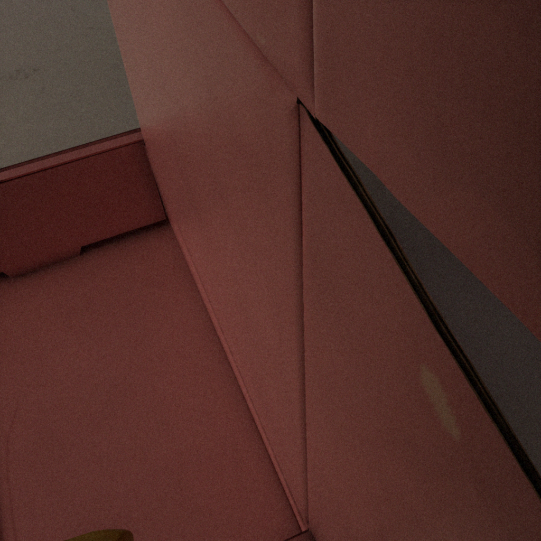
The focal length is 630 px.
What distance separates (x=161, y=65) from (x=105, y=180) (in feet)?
0.362

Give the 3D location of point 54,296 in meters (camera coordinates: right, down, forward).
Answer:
(-0.077, 0.009, 0.226)

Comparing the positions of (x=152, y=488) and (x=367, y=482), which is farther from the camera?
(x=152, y=488)

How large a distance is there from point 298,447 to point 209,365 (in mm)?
99

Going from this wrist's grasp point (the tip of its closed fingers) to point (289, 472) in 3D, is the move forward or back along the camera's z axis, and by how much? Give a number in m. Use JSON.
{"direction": "forward", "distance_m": 0.033}

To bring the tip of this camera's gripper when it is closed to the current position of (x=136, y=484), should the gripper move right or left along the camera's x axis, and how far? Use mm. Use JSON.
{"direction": "left", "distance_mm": 43}

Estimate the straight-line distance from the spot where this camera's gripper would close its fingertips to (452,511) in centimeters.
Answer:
4.2

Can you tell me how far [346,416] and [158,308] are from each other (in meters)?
0.152

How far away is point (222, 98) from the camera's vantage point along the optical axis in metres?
0.078

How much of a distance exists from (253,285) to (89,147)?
13.9 centimetres

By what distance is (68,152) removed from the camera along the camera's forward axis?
0.702ft

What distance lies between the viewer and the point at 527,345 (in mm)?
199

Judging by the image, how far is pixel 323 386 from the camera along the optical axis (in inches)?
3.05

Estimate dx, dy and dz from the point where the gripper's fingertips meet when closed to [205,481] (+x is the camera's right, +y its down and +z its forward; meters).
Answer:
(-0.023, 0.018, 0.084)

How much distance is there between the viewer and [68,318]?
218mm

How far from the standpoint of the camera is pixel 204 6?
0.235ft

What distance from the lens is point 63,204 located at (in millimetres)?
221

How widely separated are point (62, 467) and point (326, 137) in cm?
16.0

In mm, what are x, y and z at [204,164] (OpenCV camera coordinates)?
(-11, -18, 106)

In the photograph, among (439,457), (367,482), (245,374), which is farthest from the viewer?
(245,374)

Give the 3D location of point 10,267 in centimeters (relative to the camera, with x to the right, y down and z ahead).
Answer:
(-9.4, -0.1, 23.0)

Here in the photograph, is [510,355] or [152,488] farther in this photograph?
[510,355]

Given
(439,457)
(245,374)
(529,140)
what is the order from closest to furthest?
(529,140), (439,457), (245,374)

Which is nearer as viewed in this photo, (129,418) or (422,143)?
(422,143)

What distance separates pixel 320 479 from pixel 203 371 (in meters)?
0.105

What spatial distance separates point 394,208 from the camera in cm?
24.3

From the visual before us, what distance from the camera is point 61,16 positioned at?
0.372m
